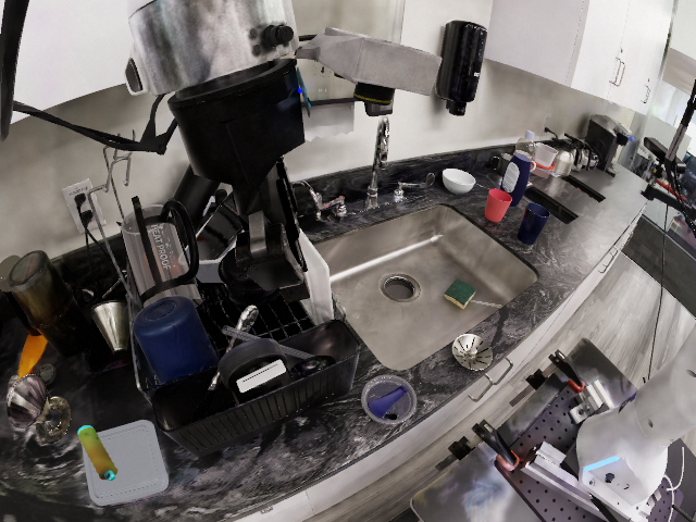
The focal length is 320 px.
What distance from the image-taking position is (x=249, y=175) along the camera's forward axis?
0.537ft

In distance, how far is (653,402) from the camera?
269 millimetres

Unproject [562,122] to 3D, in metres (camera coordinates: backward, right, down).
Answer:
(-1.441, 1.215, -0.784)

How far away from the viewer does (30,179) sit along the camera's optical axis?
1.375 ft

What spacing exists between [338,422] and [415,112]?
0.842m

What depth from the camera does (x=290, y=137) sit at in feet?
0.553

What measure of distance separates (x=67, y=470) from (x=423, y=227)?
110.0 cm

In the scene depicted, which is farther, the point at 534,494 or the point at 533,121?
the point at 533,121

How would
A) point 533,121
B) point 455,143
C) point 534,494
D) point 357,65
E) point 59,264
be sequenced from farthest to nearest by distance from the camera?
point 533,121
point 455,143
point 59,264
point 534,494
point 357,65

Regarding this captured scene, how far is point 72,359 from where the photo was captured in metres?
0.469

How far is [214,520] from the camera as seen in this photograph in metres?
0.323

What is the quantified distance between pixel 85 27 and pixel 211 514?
0.597m

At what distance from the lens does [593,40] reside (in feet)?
1.980

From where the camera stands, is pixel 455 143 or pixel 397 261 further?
pixel 455 143

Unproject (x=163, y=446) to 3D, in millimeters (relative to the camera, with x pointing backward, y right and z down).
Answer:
(-393, -288, 290)

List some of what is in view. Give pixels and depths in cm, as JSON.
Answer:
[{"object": "wall cupboard door", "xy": [596, 24], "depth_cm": 56.6}, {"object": "clear round container", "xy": [384, 397], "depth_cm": 49.1}, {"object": "glass french press", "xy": [151, 260], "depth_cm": 42.9}, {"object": "red cup", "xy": [500, 198], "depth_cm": 93.3}, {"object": "dish rack", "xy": [153, 380], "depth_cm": 38.1}]

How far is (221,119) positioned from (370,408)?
0.460m

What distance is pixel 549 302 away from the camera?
685 mm
